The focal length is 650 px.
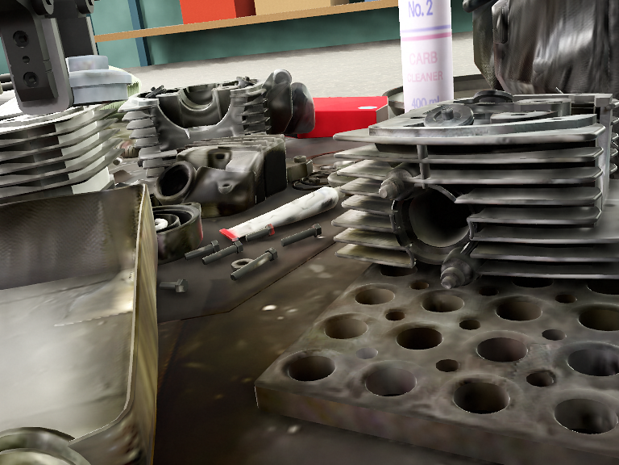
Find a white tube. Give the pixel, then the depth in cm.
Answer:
(314,200), 48.9 cm

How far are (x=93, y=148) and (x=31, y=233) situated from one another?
0.114 meters

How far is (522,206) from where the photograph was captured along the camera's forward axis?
0.308 meters

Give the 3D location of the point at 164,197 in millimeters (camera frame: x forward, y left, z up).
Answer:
(530, 118, 28)

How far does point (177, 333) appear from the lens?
341 millimetres

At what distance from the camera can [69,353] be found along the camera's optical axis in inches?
12.27

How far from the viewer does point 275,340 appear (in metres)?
0.321

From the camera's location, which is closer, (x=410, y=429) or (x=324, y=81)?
(x=410, y=429)

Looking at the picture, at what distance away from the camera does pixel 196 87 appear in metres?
0.738

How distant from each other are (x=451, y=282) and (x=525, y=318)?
0.127 feet

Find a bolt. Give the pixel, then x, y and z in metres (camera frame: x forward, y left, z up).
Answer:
(317, 232), at (0.446, -0.006, 0.000)

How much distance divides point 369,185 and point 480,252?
0.070 meters

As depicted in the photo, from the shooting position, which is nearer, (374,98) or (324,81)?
(374,98)

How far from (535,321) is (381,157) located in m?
0.101

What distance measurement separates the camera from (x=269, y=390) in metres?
0.258

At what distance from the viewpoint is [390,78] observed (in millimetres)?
1312

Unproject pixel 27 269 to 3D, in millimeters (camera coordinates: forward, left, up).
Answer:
(408, 176, -23)

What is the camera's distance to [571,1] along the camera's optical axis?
0.415 metres

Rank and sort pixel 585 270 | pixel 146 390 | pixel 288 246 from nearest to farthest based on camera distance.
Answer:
pixel 146 390
pixel 585 270
pixel 288 246
